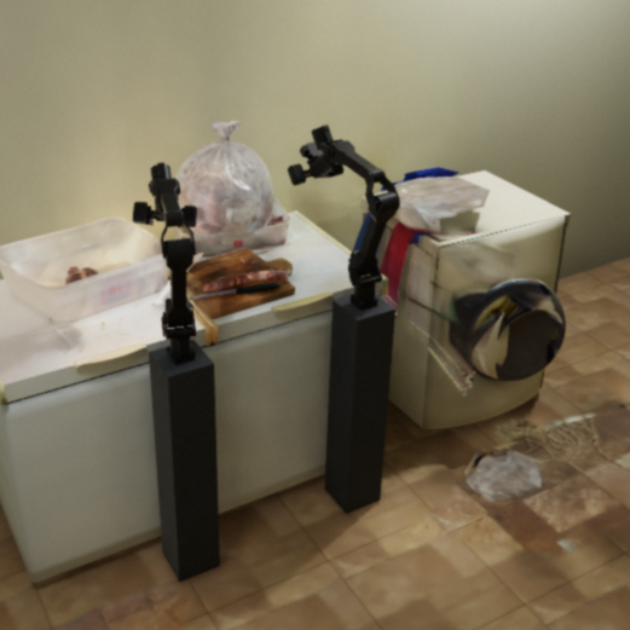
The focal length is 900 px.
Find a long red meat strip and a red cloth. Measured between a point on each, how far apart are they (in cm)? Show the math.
Long red meat strip: pixel (279, 275), depth ≈ 287.7 cm
Red cloth: pixel (391, 263), depth ≈ 326.4 cm
Offset in the image plane ≈ 41.3 cm
Depth offset = 326.4 - 287.7 = 38.7 cm
Total distance = √(offset in the image plane² + depth offset²) = √(41.3² + 38.7²) = 56.6 cm
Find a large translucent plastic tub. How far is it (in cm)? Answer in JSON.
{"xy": [120, 260], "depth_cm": 305.4}
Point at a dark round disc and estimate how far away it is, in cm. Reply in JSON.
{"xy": [538, 333], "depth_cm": 331.2}
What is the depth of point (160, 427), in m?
2.645
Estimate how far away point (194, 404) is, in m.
2.556
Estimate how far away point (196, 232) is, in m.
3.008
